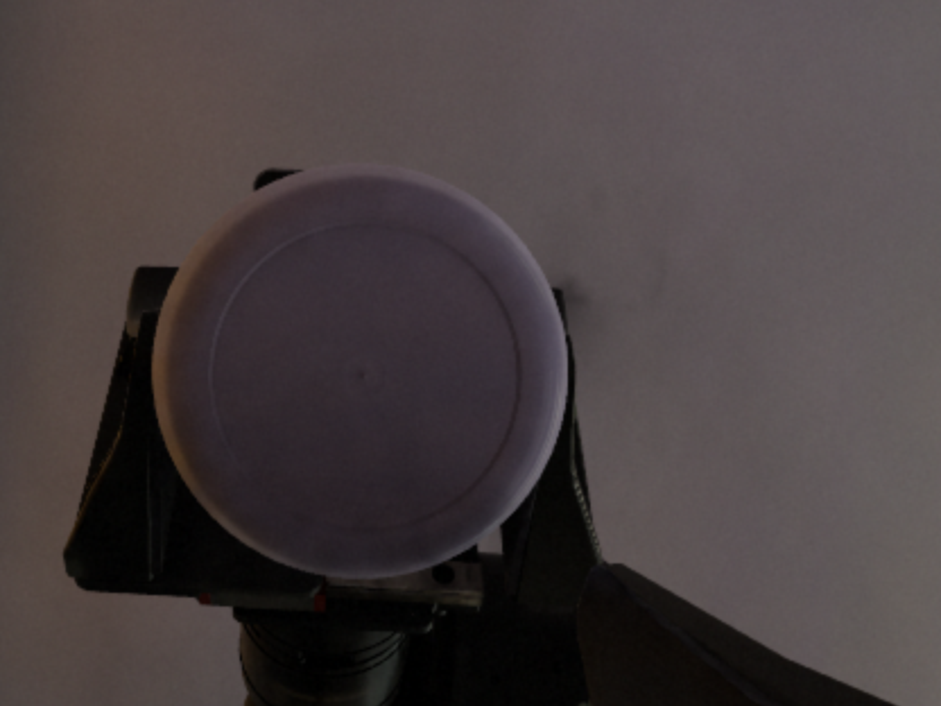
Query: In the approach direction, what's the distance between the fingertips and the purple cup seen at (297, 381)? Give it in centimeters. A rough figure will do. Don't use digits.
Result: two centimetres
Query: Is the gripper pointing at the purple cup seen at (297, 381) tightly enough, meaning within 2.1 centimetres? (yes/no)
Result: yes
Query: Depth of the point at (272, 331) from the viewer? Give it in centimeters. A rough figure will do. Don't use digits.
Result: fifteen centimetres
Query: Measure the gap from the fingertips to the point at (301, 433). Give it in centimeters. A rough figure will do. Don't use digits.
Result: two centimetres
